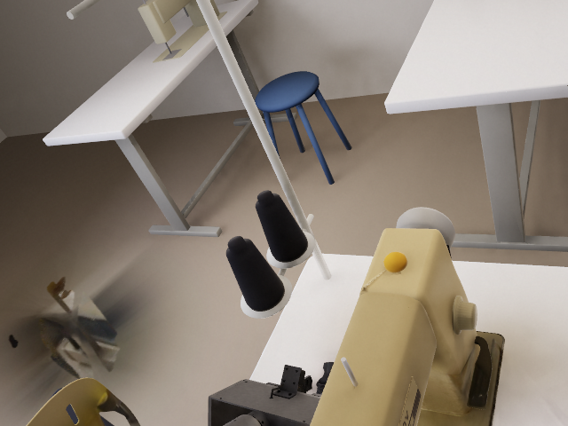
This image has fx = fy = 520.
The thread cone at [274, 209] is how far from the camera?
79 centimeters

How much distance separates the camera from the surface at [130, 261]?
257 centimeters

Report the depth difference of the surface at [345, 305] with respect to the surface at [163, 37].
-142 centimeters

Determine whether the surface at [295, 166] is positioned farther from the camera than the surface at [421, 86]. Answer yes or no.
Yes

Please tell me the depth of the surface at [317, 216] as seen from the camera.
231 centimeters

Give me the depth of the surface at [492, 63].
135 centimeters

